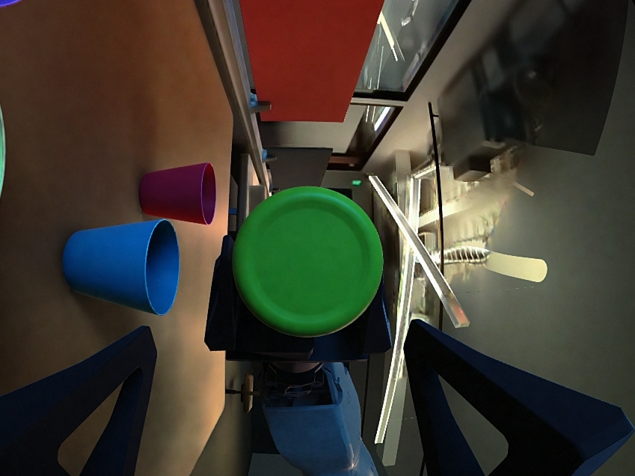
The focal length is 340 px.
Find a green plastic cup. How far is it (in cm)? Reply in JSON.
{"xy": [306, 259], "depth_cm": 11.8}
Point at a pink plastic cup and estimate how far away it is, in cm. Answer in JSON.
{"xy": [196, 183], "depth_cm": 37.8}
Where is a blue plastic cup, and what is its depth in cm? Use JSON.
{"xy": [126, 272], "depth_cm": 22.6}
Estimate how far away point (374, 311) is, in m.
0.181
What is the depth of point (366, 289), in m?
0.115
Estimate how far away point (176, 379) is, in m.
0.518
